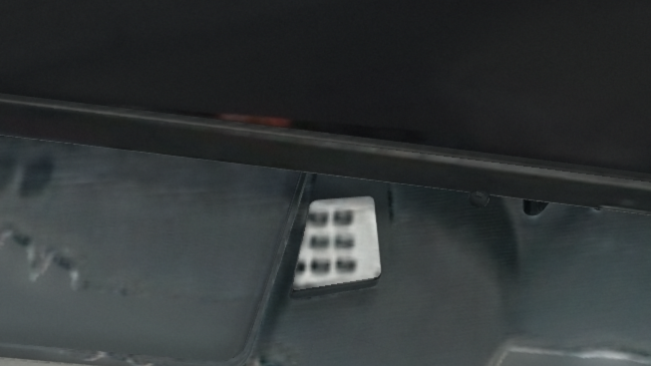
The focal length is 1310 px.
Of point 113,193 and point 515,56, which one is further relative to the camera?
point 113,193

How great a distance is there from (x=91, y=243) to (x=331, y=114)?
0.131m

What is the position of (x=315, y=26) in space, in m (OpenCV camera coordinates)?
(-0.003, -0.051, 0.428)

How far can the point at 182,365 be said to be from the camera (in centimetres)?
50.5

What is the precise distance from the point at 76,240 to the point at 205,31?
0.144 meters

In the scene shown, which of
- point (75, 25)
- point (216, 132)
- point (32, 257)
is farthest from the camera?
point (32, 257)

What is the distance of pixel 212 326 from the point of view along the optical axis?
0.525m

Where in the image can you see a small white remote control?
(337, 263)

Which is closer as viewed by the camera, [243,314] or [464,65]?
[464,65]

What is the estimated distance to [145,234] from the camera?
54.3cm

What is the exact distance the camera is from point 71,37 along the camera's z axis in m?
0.435

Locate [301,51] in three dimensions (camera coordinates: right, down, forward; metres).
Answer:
(-0.008, -0.044, 0.439)

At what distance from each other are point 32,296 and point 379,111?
16.4cm

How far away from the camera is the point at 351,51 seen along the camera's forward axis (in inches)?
17.24

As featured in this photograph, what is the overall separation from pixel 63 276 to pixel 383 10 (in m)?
0.189

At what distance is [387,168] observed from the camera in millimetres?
487

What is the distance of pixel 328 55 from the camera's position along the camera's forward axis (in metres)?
0.440

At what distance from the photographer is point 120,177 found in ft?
1.829
